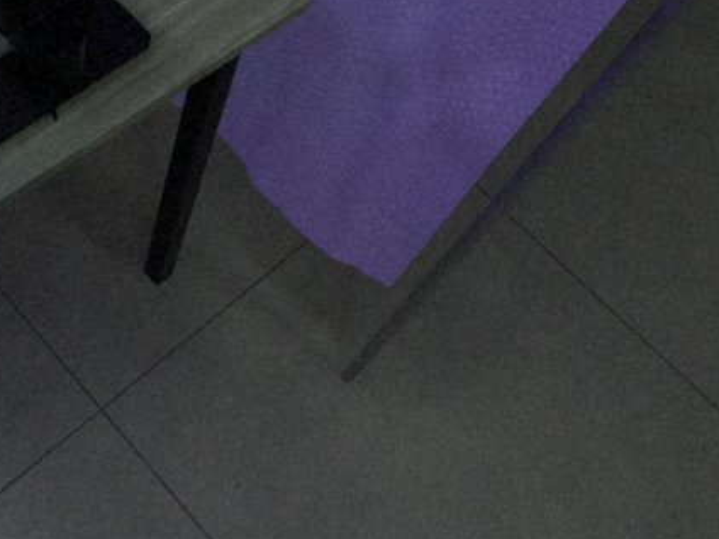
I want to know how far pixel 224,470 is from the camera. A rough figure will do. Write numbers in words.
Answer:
five feet
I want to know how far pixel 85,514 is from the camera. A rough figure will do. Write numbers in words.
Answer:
five feet
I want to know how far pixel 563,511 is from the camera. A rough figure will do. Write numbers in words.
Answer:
five feet
